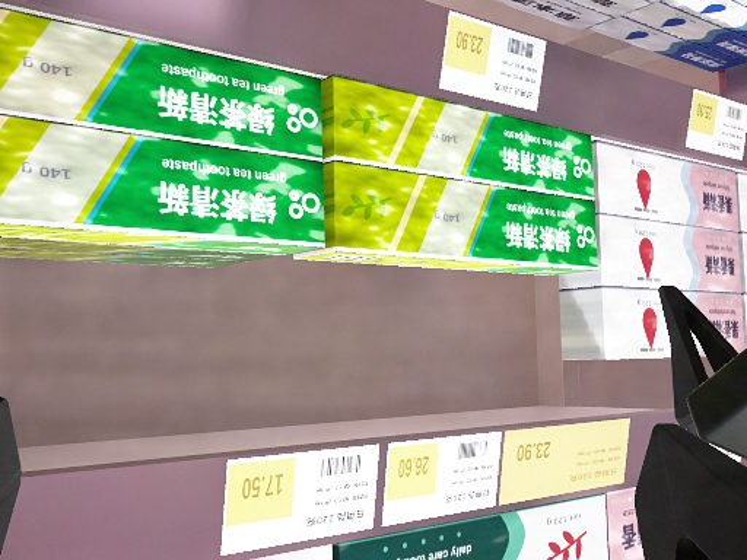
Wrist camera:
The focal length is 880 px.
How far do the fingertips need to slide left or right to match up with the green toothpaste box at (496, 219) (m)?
Right 0.084 m.
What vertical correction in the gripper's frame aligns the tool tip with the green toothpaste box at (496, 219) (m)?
Down 0.159 m.
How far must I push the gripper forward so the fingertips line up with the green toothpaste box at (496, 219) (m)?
0.384 m.
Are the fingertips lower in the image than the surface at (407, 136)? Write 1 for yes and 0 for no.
1.
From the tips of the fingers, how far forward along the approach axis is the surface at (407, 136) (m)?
0.372 m.
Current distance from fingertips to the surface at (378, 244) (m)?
0.354 m.
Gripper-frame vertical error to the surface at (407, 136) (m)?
Down 0.101 m.
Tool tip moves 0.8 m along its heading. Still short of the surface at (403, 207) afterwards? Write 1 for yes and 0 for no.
0
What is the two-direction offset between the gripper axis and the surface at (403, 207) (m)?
Right 0.025 m and down 0.132 m.
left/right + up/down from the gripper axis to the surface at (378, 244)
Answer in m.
Right 0.011 m and down 0.143 m.
